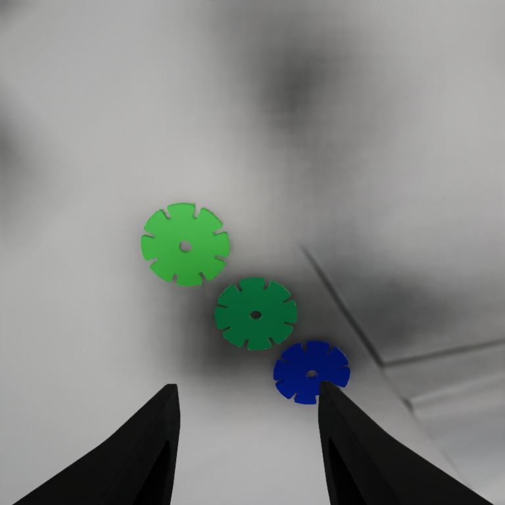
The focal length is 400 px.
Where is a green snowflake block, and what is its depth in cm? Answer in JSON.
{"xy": [254, 302], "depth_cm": 15.5}
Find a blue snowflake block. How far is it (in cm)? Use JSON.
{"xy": [290, 377], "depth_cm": 16.9}
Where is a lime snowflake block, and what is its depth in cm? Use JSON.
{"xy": [166, 231], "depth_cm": 14.4}
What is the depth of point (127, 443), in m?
0.08
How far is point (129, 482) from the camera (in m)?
0.07
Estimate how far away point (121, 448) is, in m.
0.07
